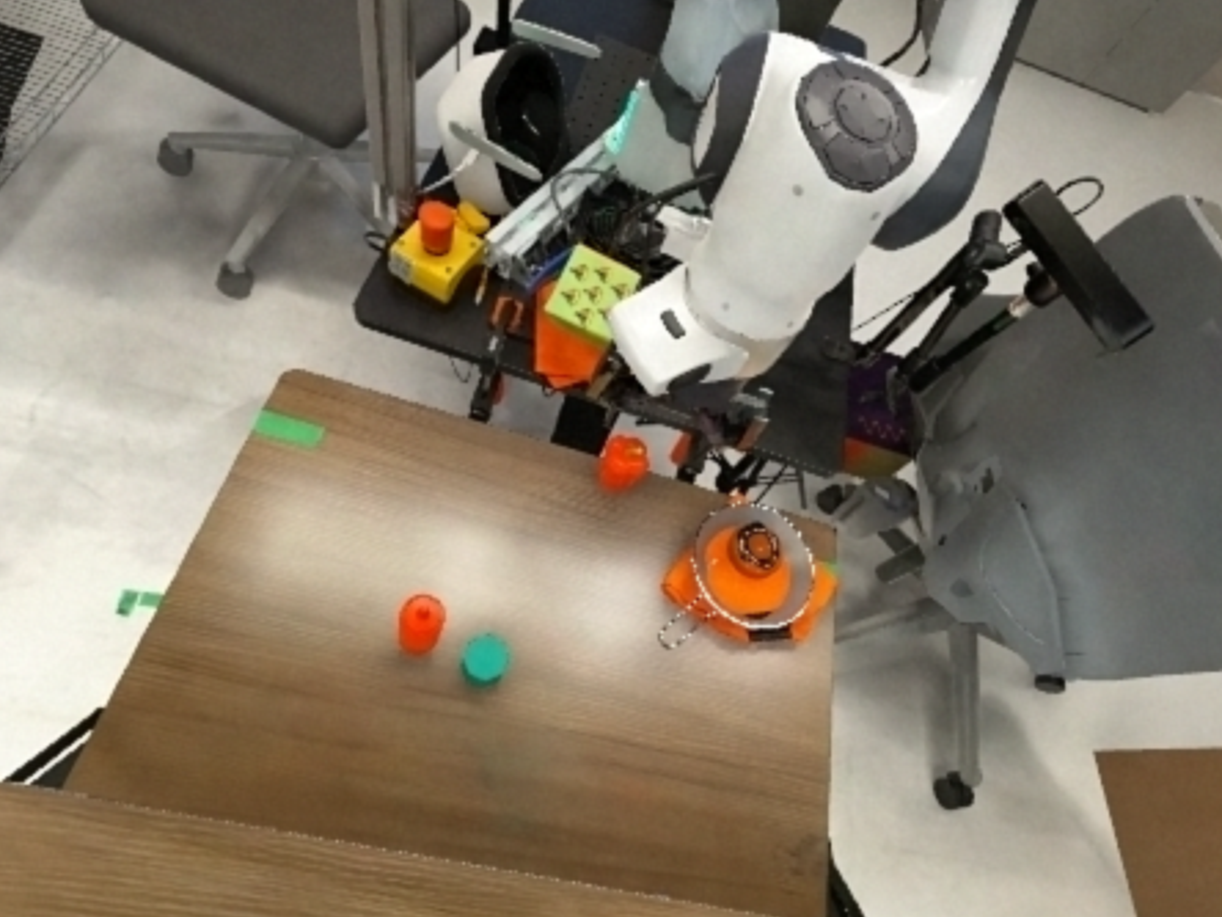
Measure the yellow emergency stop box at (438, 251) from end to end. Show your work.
Real size ≈ 9.6 cm
Edge pixels: (403, 291), (461, 228)
Apparent size = √((461 − 403)² + (291 − 228)²) = 86 px
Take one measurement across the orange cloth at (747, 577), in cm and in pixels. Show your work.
Real size ≈ 9.5 cm
Edge pixels: (705, 554), (783, 598)
Apparent size = √((783 − 705)² + (598 − 554)²) = 90 px
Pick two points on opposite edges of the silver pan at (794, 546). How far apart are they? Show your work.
Real size ≈ 12.3 cm
Edge pixels: (693, 569), (803, 609)
Apparent size = √((803 − 693)² + (609 − 569)²) = 117 px
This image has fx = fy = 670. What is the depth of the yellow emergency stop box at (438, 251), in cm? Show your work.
Depth = focal length × real size / apparent size = 670 × 9.6 / 86 = 74.8 cm
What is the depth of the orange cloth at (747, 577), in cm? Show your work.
Depth = focal length × real size / apparent size = 670 × 9.5 / 90 = 70.7 cm
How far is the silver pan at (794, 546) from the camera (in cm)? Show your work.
Depth = focal length × real size / apparent size = 670 × 12.3 / 117 = 70.4 cm
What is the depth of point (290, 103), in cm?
111.5
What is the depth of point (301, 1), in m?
1.208
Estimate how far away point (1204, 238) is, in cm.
57.7
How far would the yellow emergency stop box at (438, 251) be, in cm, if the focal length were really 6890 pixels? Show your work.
Depth = focal length × real size / apparent size = 6890 × 9.6 / 86 = 769.1 cm
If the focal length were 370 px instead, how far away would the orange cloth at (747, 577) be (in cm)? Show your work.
Depth = focal length × real size / apparent size = 370 × 9.5 / 90 = 39.1 cm
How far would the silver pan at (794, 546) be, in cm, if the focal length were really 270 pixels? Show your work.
Depth = focal length × real size / apparent size = 270 × 12.3 / 117 = 28.4 cm
